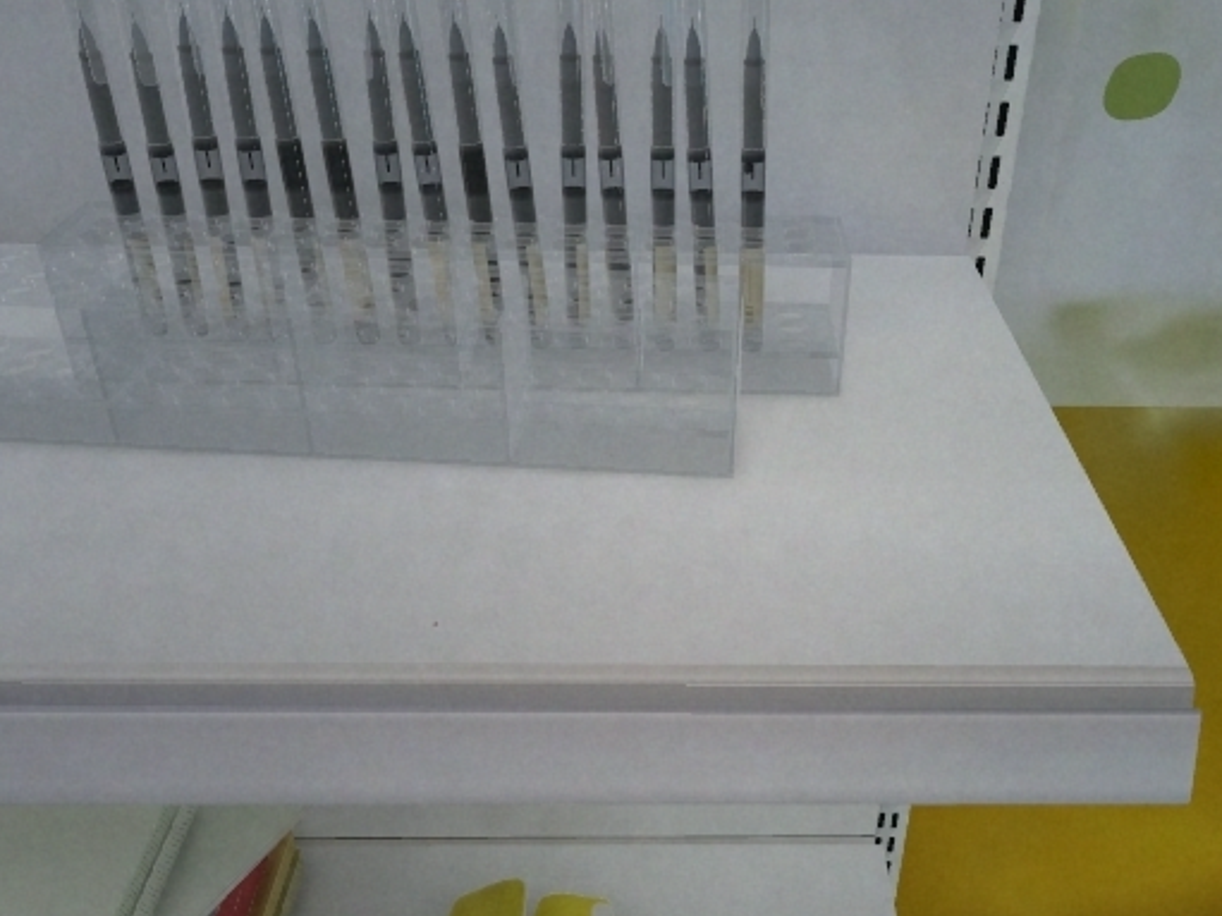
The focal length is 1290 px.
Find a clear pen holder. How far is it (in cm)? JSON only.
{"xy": [807, 369], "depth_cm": 52.7}
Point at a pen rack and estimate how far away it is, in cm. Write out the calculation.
Location: (178, 417)
Edge pixels: (288, 456), (297, 256)
Span in pixels = √((297 - 288)² + (456 - 256)²) = 200 px
Real span ≈ 7.3 cm
Distance from the camera = focal length · real span / span in pixels = 1290 · 7.3 / 200 = 47.1 cm
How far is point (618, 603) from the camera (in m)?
0.393
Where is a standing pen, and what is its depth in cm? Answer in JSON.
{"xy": [575, 75], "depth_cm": 47.8}
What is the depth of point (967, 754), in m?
0.366
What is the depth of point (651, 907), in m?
0.858
